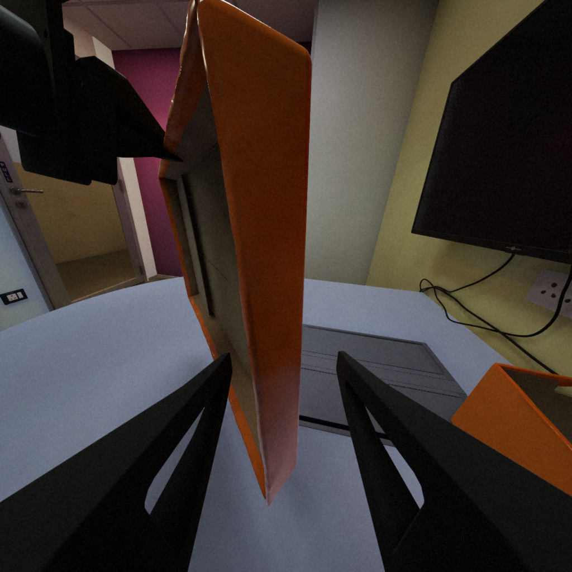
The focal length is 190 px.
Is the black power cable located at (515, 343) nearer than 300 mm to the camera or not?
no
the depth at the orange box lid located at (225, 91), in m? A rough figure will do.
0.05 m
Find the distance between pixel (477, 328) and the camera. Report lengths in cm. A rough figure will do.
63 cm
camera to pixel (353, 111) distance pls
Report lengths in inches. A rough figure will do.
56 in
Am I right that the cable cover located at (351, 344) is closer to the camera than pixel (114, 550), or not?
no
